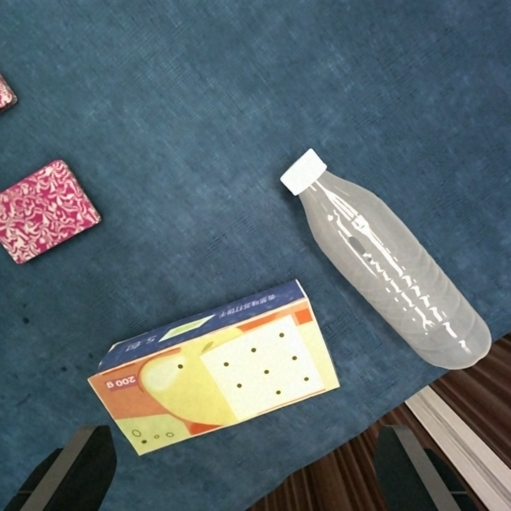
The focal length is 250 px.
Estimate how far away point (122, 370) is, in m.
0.208
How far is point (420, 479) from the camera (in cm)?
6.1
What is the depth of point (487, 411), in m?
0.365
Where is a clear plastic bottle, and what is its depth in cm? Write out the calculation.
Position in the image: (402, 289)
Edges: (312, 182), (476, 362)
Span in pixels = √((476 − 312)² + (362 − 182)²) = 244 px
Actual span ≈ 20.2 cm
Depth = focal length × actual span ÷ span in pixels = 250 × 20.2 ÷ 244 = 20.7 cm
